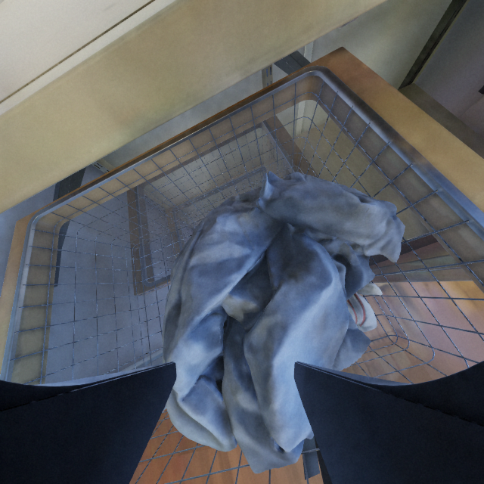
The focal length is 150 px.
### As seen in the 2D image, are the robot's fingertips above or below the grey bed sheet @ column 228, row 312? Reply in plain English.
The robot's fingertips appear below the grey bed sheet @ column 228, row 312 in the 2D image.

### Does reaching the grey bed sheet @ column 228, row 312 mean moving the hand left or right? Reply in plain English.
The grey bed sheet @ column 228, row 312 is positioned to the gripper's left.

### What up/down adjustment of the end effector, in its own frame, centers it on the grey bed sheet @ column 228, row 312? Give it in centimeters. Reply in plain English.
The gripper's vertical error to the grey bed sheet @ column 228, row 312, expressed in its own frame, is 1.5 cm down.

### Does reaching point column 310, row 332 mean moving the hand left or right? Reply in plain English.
Point column 310, row 332 is positioned to the gripper's right.

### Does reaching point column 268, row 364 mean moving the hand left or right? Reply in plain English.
Point column 268, row 364 is positioned to the gripper's right.

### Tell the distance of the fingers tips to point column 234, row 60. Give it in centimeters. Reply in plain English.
The separation between the fingertips and point column 234, row 60 measures 17.7 cm.

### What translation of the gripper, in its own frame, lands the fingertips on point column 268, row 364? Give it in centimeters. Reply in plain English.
The fingertips will meet point column 268, row 364 after a gripper-frame move of 2.5 cm right, 1.9 cm down and 2.0 cm forward.

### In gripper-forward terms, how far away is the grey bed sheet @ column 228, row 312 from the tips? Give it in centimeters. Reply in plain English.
To be level with the grey bed sheet @ column 228, row 312, the gripper must still advance 8.1 cm.

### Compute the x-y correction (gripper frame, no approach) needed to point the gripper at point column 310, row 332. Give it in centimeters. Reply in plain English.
In the gripper frame, pointing the fingers straight at point column 310, row 332 calls for a shift of 7.2 cm right and 1.8 cm down.

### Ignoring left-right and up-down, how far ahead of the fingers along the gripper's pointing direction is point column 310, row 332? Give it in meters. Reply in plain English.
The approach-axis offset between the TCP and point column 310, row 332 is 0.052 m.

